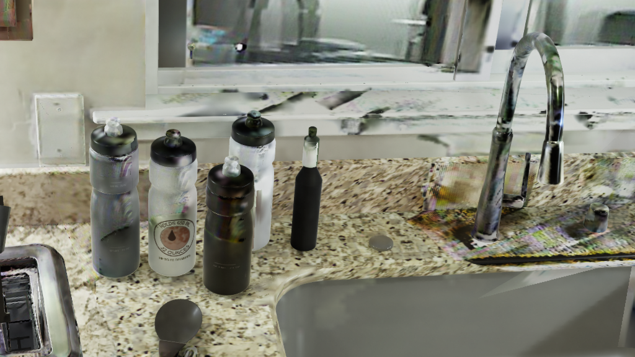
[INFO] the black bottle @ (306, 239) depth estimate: 1.82 m
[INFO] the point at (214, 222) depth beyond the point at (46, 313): 0.30 m
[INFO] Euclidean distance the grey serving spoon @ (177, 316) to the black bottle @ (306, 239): 0.27 m
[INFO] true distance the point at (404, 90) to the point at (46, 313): 0.79 m
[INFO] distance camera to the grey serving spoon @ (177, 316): 1.65 m
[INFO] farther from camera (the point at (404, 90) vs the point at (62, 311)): The point at (404, 90)
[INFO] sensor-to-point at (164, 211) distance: 1.68 m
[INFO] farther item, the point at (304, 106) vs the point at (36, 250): The point at (304, 106)
